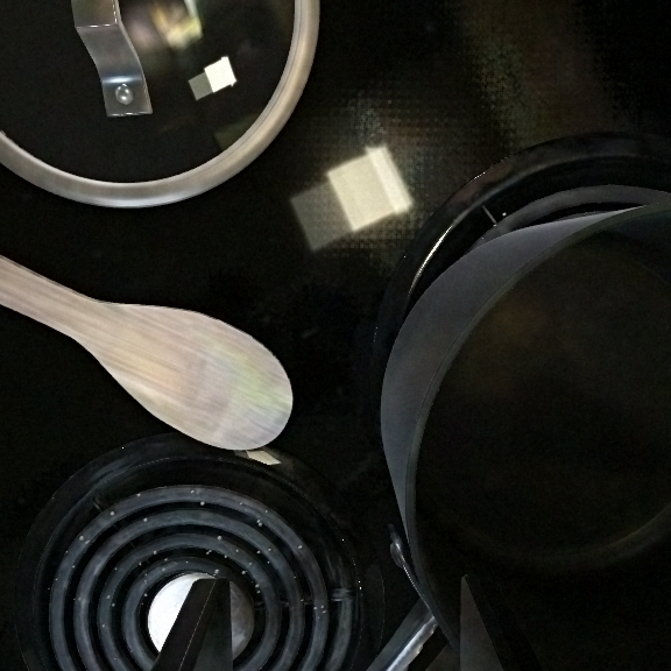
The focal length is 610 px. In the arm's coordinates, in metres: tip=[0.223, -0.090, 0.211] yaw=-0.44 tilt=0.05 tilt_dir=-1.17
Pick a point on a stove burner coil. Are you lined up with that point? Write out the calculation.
Stove burner coil: at (161, 599)
Going straight down, the gripper lands at: (332, 400)
Gap right in the image ≈ -0.085 m
Gap up in the image ≈ -0.097 m
Image right, in the arm's axes = (cos(yaw), sin(yaw)) = (cos(-0.44), sin(-0.44)) = (0.905, -0.426)
Image up, in the arm's axes = (-sin(yaw), cos(yaw)) = (0.426, 0.905)
Move = gap right * image right + gap up * image up = -0.085 * (0.905, -0.426) + (-0.097) * (0.426, 0.905) = (-0.118, -0.052) m
Goal = tip + move = (0.223, -0.090) + (-0.118, -0.052) = (0.105, -0.142) m
Length of the move = sqrt((-0.118)^2 + (-0.052)^2) = 0.129 m
Lined up (within 0.02 m)? 0.129 >= 0.02, so no
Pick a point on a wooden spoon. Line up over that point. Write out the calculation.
Wooden spoon: at (188, 376)
Going straight down, the gripper lands at: (332, 400)
Gap right in the image ≈ -0.069 m
Gap up in the image ≈ 0.014 m
Image right, in the arm's axes = (cos(yaw), sin(yaw)) = (cos(-0.44), sin(-0.44)) = (0.905, -0.426)
Image up, in the arm's axes = (-sin(yaw), cos(yaw)) = (0.426, 0.905)
Move = gap right * image right + gap up * image up = -0.069 * (0.905, -0.426) + 0.014 * (0.426, 0.905) = (-0.056, 0.042) m
Goal = tip + move = (0.223, -0.090) + (-0.056, 0.042) = (0.167, -0.048) m
Length of the move = sqrt((-0.056)^2 + 0.042^2) = 0.070 m
Already lined up (within 0.02 m)? 0.070 >= 0.02, so no
